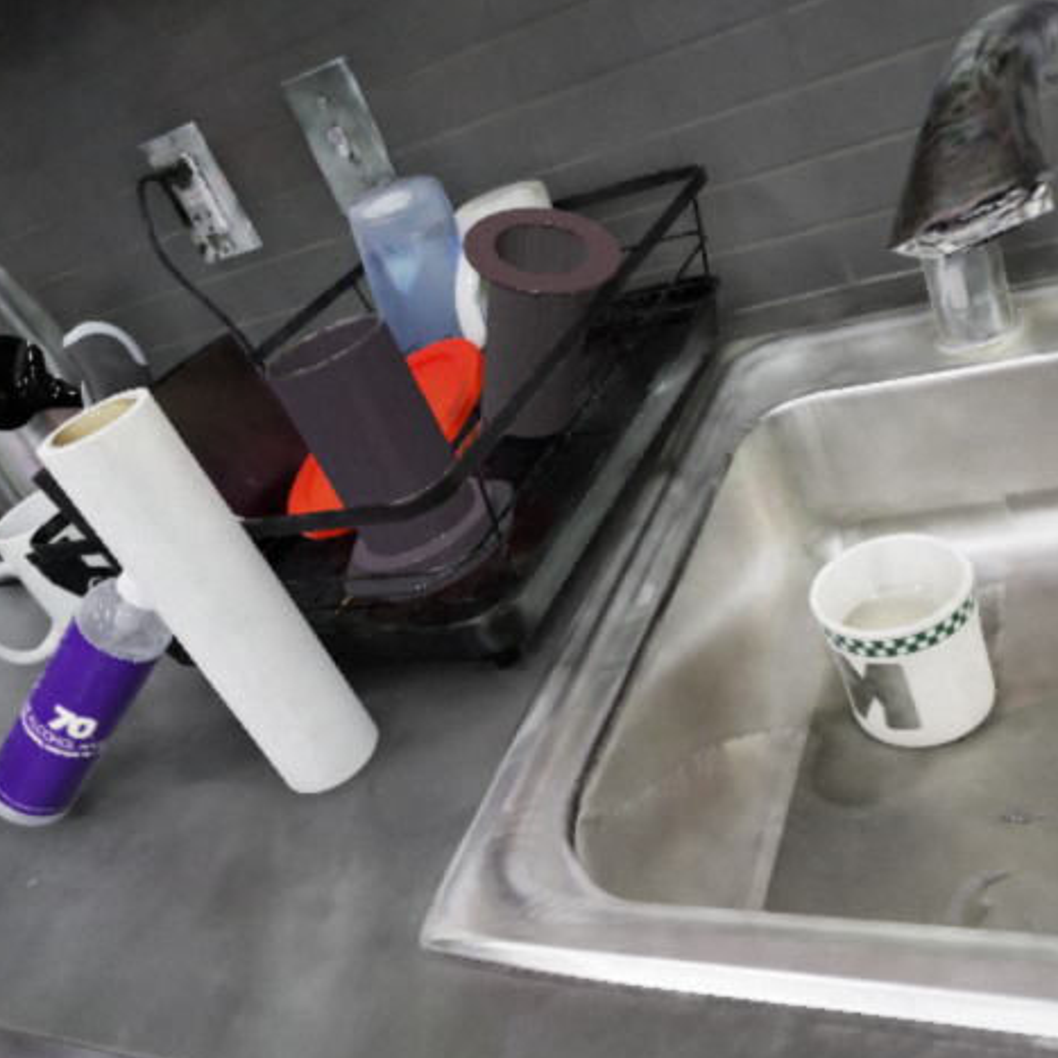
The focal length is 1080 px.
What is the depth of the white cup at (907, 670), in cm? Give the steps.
Physical span ≈ 11.3 cm
Edges: (882, 537), (922, 747)
Span in the image = √((922 - 882)² + (747 - 537)²) = 214 px
Depth = focal length × physical span / span in the image = 1080 × 11.3 / 214 = 57.0 cm
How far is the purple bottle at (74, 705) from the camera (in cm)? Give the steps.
Physical span ≈ 4.8 cm
Edges: (36, 682), (117, 731)
Span in the image = √((117 - 36)² + (731 - 682)²) = 95 px
Depth = focal length × physical span / span in the image = 1080 × 4.8 / 95 = 54.6 cm
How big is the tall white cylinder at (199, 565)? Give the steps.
Physical span ≈ 20.8 cm
Edges: (84, 411), (355, 773)
Span in the image = √((355 - 84)² + (773 - 411)²) = 452 px
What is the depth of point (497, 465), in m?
0.719
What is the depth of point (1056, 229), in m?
0.704
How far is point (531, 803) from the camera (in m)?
0.457
